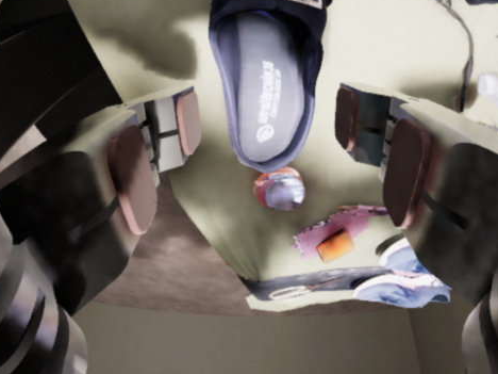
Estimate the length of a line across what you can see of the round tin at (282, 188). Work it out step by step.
True span ≈ 6.3 cm
Edge pixels: (255, 195), (303, 184)
Apparent span = √((303 - 255)² + (195 - 184)²) = 49 px
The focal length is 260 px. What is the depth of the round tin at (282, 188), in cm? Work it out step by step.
Depth = focal length · true span / apparent span = 260 · 6.3 / 49 = 33.4 cm
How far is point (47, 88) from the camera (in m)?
0.23
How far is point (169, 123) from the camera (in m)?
0.10
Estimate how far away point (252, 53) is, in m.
0.17
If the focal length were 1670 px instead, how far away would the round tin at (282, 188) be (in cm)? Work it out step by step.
Depth = focal length · true span / apparent span = 1670 · 6.3 / 49 = 214.7 cm
